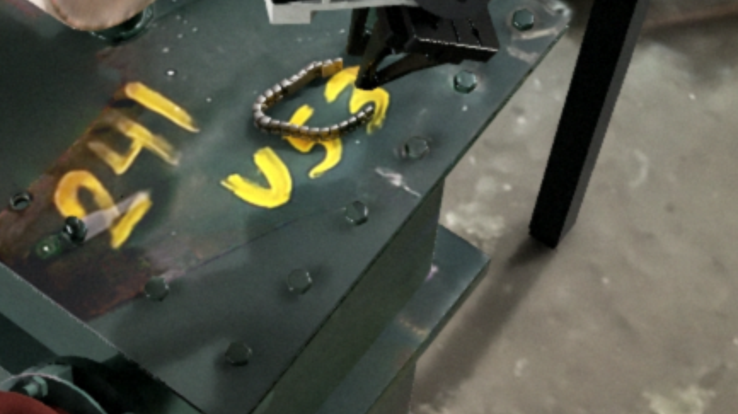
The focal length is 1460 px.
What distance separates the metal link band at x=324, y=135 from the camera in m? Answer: around 1.03 m
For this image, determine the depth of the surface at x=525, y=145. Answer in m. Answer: around 2.02 m
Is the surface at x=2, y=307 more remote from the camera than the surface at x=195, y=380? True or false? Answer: true
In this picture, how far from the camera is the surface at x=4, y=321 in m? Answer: around 1.35 m
